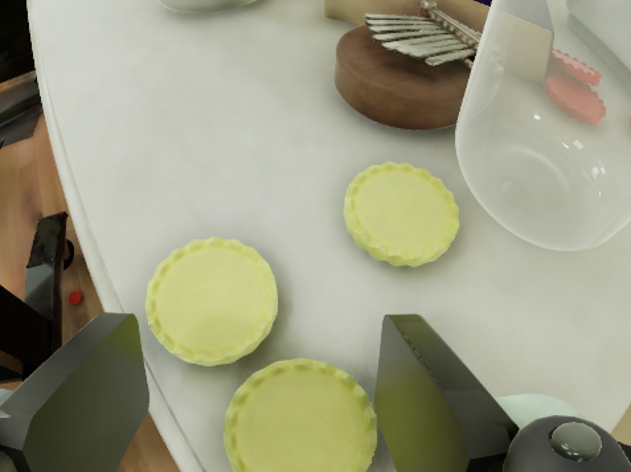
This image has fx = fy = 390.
The brown kalimba @ (369,62) and the yellow disc @ (289,438) are 11 cm apart.
The estimated depth of the yellow disc @ (289,438) from the camera is 7 cm.
By my estimate, the brown kalimba @ (369,62) is 12 cm from the camera.
Looking through the camera, the spot at (159,362) is about 8 cm away.
Measured point to point, the spot at (159,362) and the spot at (1,106) are 163 cm apart.
In the comparison between the spot at (406,136) and the spot at (1,106), the closer to the camera is the spot at (406,136).
The camera is separated from the spot at (246,210) by 11 cm.
The real-world distance between the spot at (626,236) and the spot at (406,136) is approximately 9 cm.
